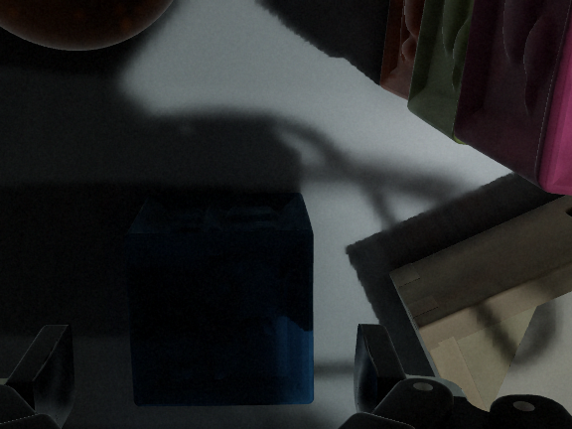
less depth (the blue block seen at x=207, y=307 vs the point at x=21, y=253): The blue block seen at x=207, y=307.
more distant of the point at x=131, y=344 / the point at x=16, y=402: The point at x=131, y=344.
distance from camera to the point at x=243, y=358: 24.2 cm.
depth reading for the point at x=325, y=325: 29.5 cm.
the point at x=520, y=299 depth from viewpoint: 23.8 cm.
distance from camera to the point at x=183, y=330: 23.7 cm.
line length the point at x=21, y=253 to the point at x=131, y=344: 7.1 cm.
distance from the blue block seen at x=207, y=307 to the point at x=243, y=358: 2.0 cm.
